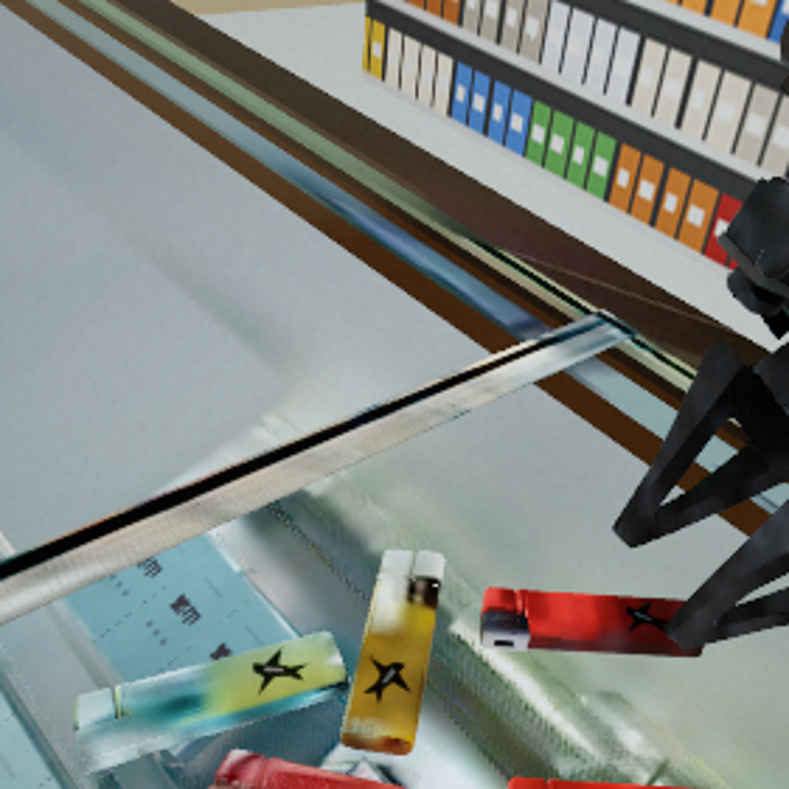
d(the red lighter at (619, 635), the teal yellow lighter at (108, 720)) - 0.167m
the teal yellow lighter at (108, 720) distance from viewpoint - 0.284m
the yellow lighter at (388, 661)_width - 0.023m
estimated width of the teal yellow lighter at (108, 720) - 0.022m
